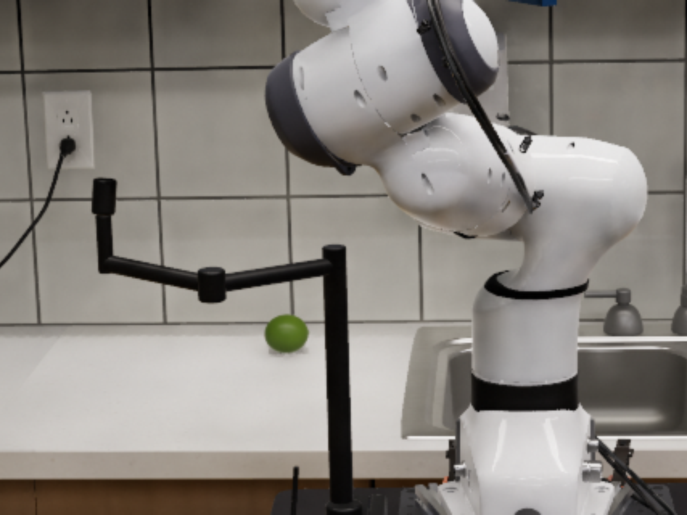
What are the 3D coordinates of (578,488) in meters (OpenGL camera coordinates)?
(0.237, -0.233, -2.079)

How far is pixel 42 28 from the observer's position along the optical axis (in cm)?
314.6

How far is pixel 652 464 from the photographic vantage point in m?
2.578

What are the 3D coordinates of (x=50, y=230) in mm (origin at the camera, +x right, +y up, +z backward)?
(-459, 42, -3218)

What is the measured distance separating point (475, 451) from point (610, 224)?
0.896 feet

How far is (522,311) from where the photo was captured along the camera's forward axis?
209.7cm

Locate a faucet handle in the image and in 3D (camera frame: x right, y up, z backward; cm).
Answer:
[620, 296], at (41.5, -5.9, -308.3)

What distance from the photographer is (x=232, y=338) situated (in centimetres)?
314.7

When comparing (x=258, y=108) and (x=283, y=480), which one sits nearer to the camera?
(x=283, y=480)

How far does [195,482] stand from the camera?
266.2 centimetres

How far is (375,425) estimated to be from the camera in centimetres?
270.0

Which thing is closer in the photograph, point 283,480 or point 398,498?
point 398,498

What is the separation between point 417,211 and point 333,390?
1.100 feet

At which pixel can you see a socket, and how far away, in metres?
[65, 116], 3.168 metres

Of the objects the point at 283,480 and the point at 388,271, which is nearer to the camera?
the point at 283,480

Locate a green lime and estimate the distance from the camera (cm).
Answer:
(288,332), 302.4 cm

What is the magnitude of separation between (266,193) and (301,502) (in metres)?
0.900

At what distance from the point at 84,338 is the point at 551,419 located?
122.5 cm

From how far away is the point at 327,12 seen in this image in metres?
1.831

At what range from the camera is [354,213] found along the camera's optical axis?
317.6 cm
